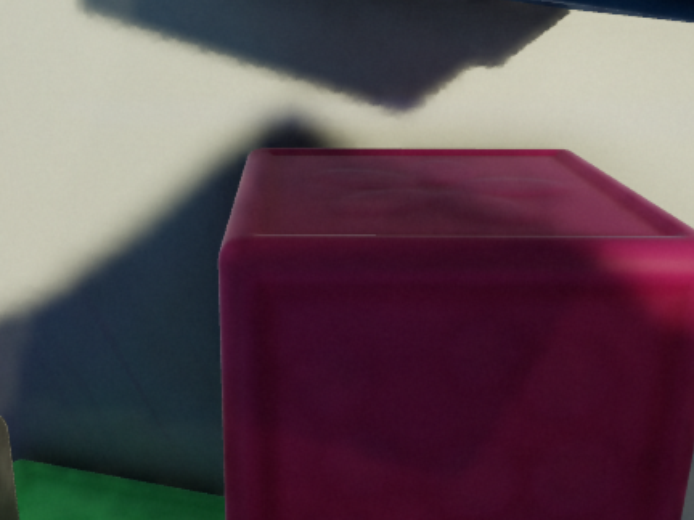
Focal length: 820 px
**How much greater is the camera distance to the spot at pixel (135, 39) than to the spot at pixel (269, 337)?**
Approx. 1.6 inches

**How far is the magenta cube located at (463, 477) located from the spot at pixel (135, 39)?**
Approx. 3.3 inches

**Which is farther away in this picture, the magenta cube located at (463, 477) or the spot at pixel (389, 113)?**
The spot at pixel (389, 113)

**The spot at pixel (471, 445) or the spot at pixel (521, 87), which one's closer?**
The spot at pixel (471, 445)

**In this picture, how far from the camera is the spot at pixel (21, 342)?**
Approx. 5.7 inches

**How far from the camera would you say the spot at pixel (140, 21) is?**
Approx. 5.1 inches

**Distance from the spot at pixel (21, 342) to the spot at pixel (471, 445)?**
Approx. 3.5 inches

